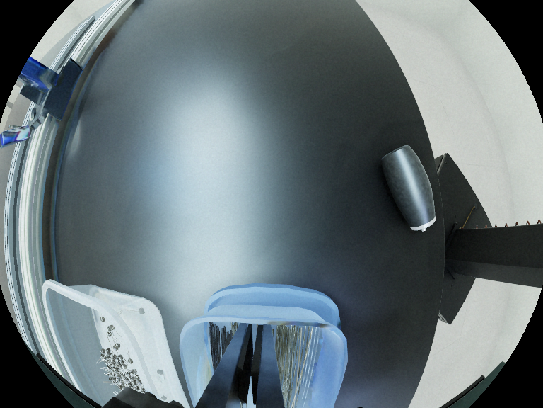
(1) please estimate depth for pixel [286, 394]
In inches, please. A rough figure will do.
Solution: The camera sees pixel [286, 394] at a depth of 3 inches.
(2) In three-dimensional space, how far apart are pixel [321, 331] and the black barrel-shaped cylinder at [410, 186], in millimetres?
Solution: Measured point to point, pixel [321, 331] and the black barrel-shaped cylinder at [410, 186] are 98 millimetres apart.
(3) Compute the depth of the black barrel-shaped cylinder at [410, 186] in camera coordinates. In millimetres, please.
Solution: From the viewpoint of this photo, the black barrel-shaped cylinder at [410, 186] is 89 millimetres away.
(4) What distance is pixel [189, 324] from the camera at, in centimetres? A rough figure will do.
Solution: In camera coordinates, pixel [189, 324] has a depth of 7 centimetres.
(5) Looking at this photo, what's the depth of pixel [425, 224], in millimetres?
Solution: The estimated depth of pixel [425, 224] from the camera is 89 millimetres.
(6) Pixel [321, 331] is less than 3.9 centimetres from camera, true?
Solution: Nope.
